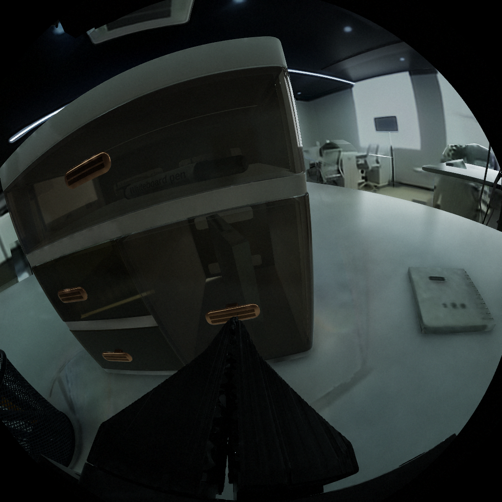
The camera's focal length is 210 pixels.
Is the white notepad seen at (460, 306) found on the right side of the jaws from the camera's view? Reply YES or NO. -> YES
Lateral offset, tool tip to the spot at (214, 70) (centimetres)? -> Left 0.9 cm
What's the along-axis gap between the gripper tips and the spot at (292, 359) (centimetres)? -> ~3.7 cm
Is the spot at (287, 196) located at the right of the gripper, in this picture? Reply YES or NO. -> YES
